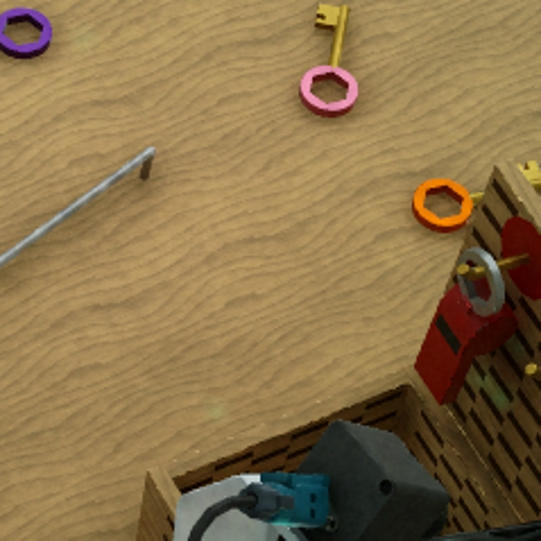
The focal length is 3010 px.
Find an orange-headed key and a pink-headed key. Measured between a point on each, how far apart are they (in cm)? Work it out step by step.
Orange-headed key: pixel (431, 220), depth: about 109.3 cm
Pink-headed key: pixel (308, 100), depth: about 112.1 cm
Gap in the image plane: about 6.2 cm
Depth gap = 112.1 - 109.3 = 2.8 cm
Total distance = sqrt(gap in the image plane^2 + depth gap^2) = sqrt(6.2^2 + 2.8^2) = 6.8 cm
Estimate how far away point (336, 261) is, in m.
1.083
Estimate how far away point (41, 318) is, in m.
1.056
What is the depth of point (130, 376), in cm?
104.5
